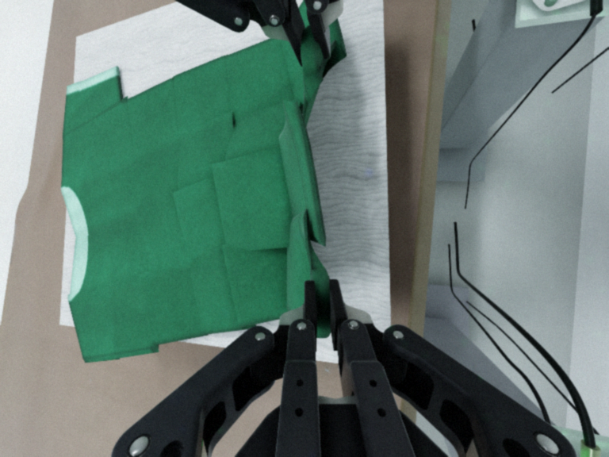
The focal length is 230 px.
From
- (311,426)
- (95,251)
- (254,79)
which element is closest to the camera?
(311,426)

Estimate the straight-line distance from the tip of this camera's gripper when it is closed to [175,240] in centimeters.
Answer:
19.9

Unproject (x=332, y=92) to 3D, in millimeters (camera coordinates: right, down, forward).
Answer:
(28, -136, 234)

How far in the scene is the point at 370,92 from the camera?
22.3 cm

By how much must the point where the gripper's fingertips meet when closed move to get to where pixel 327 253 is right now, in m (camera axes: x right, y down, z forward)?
(0.011, -0.018, 0.072)

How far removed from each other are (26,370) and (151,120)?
0.591m

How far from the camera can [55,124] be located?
19.36 inches

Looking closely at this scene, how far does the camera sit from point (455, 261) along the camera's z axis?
933mm

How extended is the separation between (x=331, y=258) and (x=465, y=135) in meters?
0.880

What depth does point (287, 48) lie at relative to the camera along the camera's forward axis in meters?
0.241

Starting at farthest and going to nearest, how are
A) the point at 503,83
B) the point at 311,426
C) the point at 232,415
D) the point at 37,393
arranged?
the point at 503,83 > the point at 37,393 > the point at 232,415 > the point at 311,426

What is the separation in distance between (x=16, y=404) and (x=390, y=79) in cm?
90.7

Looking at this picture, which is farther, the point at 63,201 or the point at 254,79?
the point at 63,201

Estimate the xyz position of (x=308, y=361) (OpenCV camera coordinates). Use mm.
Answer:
(2, 49, 87)

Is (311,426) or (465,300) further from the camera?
(465,300)

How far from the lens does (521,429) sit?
0.225 feet

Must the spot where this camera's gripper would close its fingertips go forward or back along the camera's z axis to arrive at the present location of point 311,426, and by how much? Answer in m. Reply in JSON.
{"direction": "back", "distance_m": 0.087}

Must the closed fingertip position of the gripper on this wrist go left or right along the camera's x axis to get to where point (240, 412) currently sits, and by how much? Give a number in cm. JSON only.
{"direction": "left", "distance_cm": 3.7}

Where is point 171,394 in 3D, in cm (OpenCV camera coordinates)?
(-4.5, 5.6, 7.9)

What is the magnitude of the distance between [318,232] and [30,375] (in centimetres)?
70.5

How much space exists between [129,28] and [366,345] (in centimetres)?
47.0

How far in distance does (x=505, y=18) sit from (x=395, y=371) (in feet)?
2.071

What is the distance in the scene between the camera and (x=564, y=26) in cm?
40.4

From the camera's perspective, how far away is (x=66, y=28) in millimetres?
500

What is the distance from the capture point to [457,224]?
938 millimetres

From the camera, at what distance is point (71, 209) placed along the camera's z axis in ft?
1.058

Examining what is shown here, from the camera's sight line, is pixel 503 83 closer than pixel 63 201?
No
